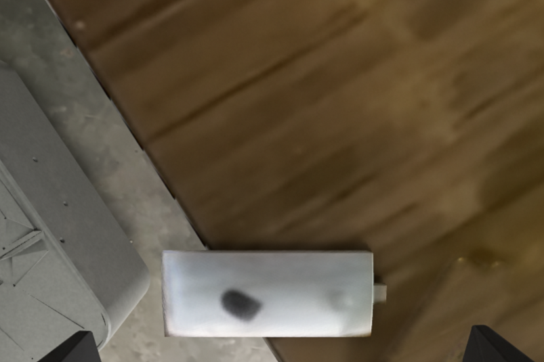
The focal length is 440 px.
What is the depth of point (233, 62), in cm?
12.7
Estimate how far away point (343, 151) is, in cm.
13.1
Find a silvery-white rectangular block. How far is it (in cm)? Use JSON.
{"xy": [280, 281], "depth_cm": 13.0}
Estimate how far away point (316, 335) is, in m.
0.136
